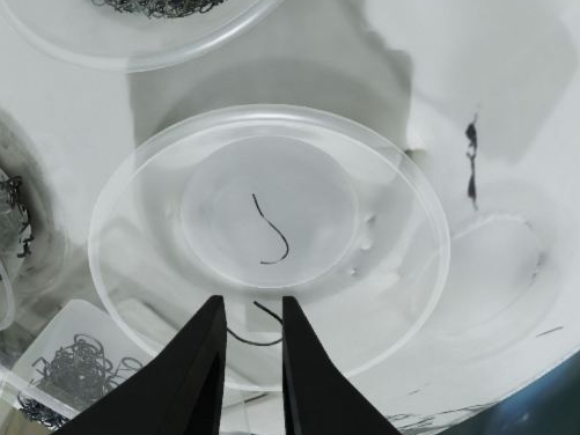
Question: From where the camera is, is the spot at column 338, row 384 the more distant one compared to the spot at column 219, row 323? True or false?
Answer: False.

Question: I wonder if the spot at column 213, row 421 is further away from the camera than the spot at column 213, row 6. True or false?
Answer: False.

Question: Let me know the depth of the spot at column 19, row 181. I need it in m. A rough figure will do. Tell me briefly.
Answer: Roughly 0.13m.

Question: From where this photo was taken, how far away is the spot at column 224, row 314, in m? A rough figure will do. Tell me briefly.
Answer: Approximately 0.09m.

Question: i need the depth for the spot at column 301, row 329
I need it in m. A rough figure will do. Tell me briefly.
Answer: Maybe 0.07m.

